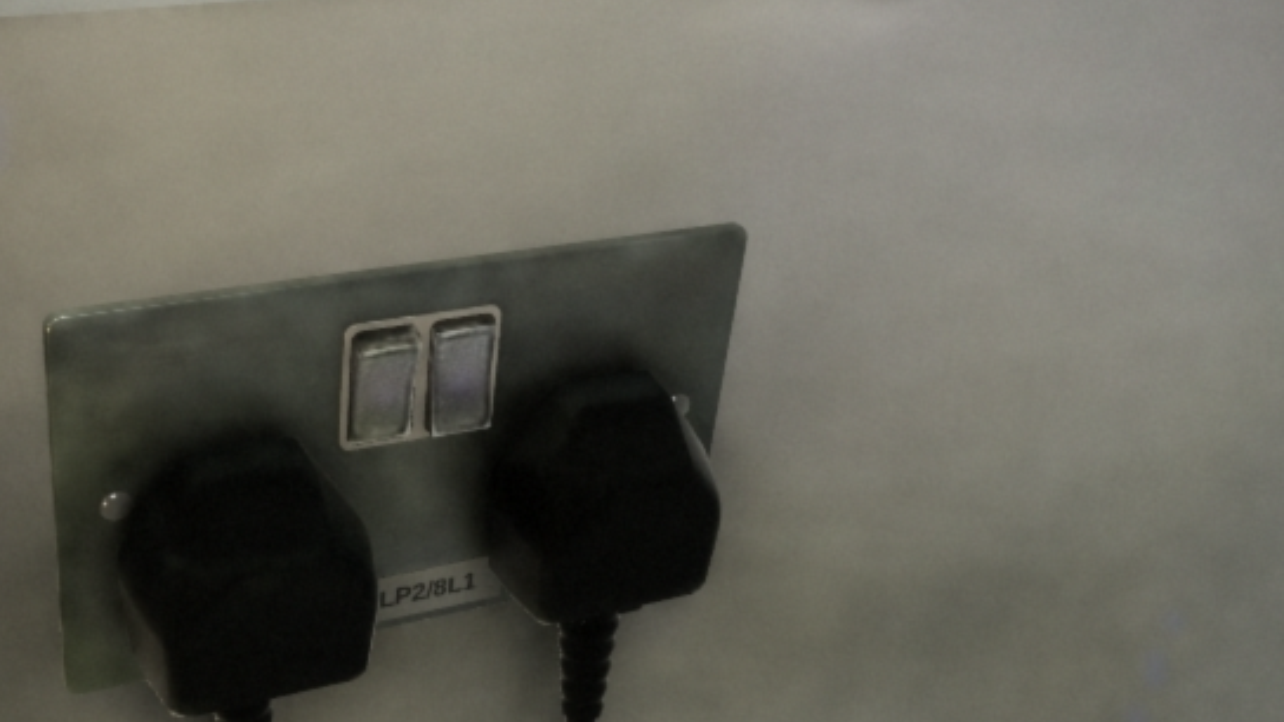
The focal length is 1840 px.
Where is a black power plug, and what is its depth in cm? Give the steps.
Pixel: (258, 624)
Opposite edges: (153, 687), (342, 493)
Size in pixels = √((342 − 153)² + (687 − 493)²) = 271 px
Actual size ≈ 5.1 cm
Distance = focal length × actual size ÷ size in pixels = 1840 × 5.1 ÷ 271 = 34.6 cm
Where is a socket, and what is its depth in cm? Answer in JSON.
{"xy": [130, 364], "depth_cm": 32.9}
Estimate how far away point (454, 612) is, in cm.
39.8
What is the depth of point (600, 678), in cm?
40.1
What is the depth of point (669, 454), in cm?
37.4
